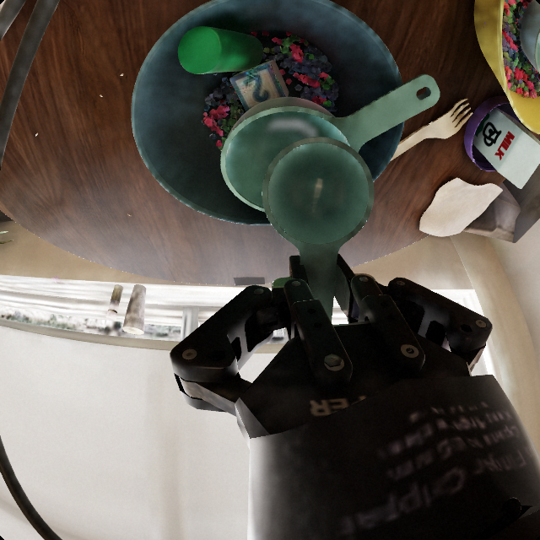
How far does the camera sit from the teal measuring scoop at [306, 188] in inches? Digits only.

6.4

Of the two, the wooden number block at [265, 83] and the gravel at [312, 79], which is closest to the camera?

wooden number block

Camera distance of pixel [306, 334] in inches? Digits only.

3.3

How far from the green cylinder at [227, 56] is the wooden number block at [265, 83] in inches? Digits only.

1.5

